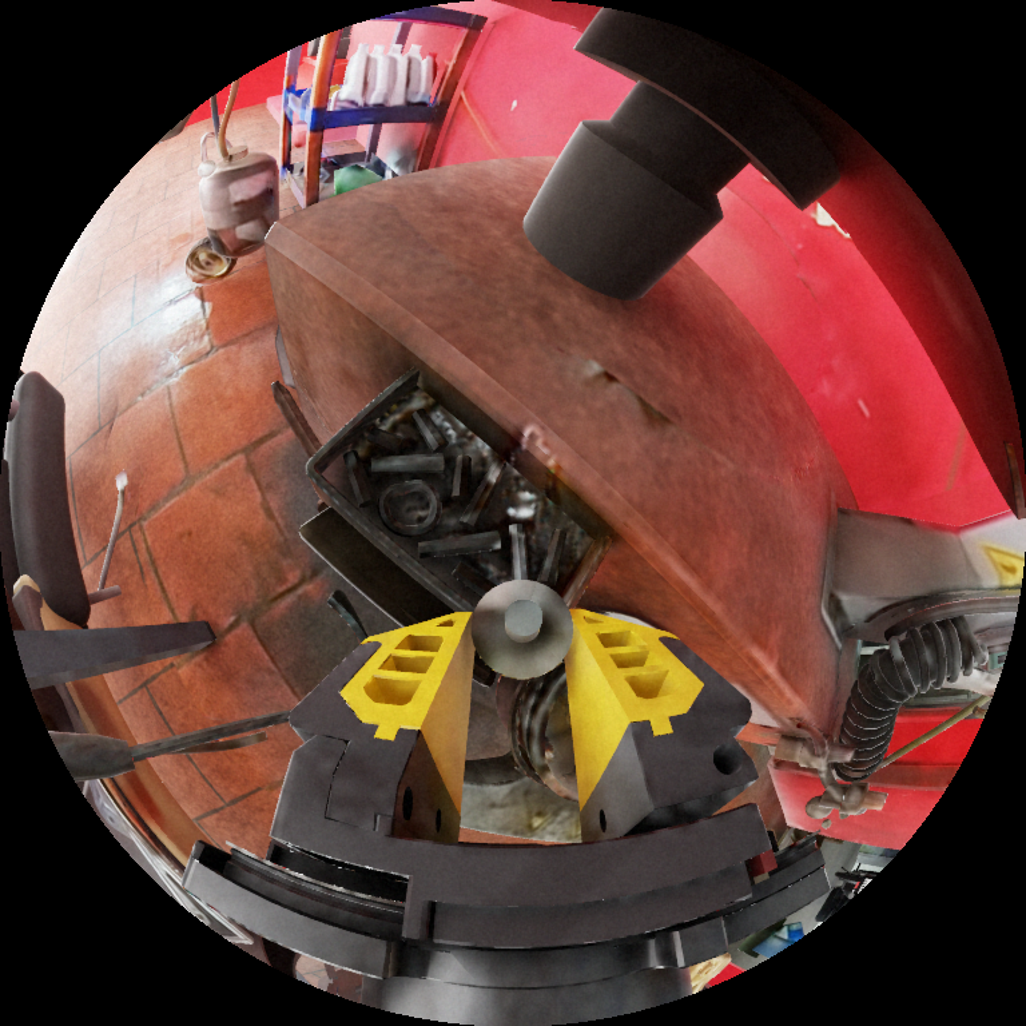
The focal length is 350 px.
Quick one: depth of the small filter?

About 8.8 centimetres.

How broad is the small filter?

About 2.9 centimetres.

To pick up the dark metal ring, how wide is it across?

About 3.1 centimetres.

